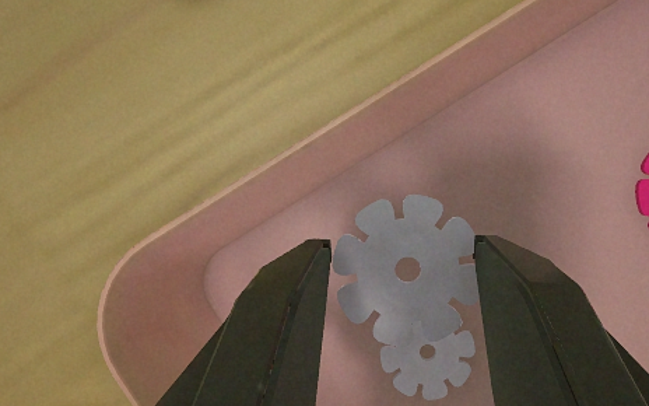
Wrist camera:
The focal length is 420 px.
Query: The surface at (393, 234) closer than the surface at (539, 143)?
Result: yes
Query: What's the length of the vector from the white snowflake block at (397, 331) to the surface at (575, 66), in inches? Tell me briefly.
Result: About 4.3 inches, straight-line.
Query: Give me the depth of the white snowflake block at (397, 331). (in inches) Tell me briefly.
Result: 3.5 inches.
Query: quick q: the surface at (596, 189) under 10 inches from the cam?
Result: yes
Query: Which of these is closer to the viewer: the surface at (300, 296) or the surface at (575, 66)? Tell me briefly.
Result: Pretty sure it's the surface at (300, 296).
